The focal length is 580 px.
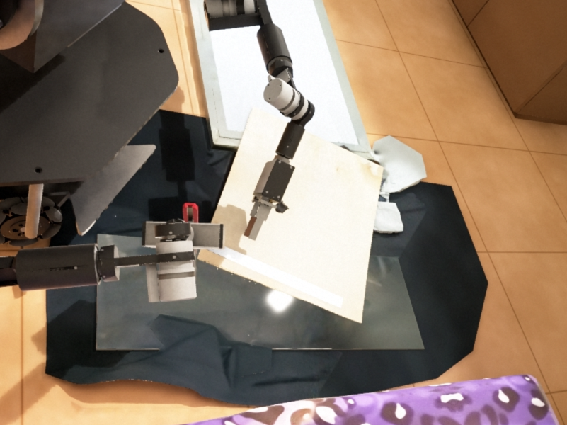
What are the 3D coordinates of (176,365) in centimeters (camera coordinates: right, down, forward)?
(-20.8, 29.7, 112.8)

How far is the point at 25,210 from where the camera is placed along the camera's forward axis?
1034 millimetres

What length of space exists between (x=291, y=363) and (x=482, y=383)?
0.41 metres

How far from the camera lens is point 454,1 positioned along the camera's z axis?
2.40 meters

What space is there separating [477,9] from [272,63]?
1.32 meters

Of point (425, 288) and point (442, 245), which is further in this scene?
point (442, 245)

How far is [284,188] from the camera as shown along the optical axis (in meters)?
1.22

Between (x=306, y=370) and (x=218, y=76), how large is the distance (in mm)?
834

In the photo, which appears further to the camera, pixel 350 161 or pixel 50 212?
pixel 350 161

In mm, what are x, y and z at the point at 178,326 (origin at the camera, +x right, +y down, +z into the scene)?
(-212, 231, 1172)

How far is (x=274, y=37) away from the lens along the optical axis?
1331 millimetres

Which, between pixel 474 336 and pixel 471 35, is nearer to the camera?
pixel 474 336

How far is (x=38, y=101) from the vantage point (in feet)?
3.14

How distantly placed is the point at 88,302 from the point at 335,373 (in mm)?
544

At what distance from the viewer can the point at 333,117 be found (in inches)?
67.29

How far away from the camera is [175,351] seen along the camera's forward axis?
114.8cm

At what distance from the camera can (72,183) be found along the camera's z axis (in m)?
1.11
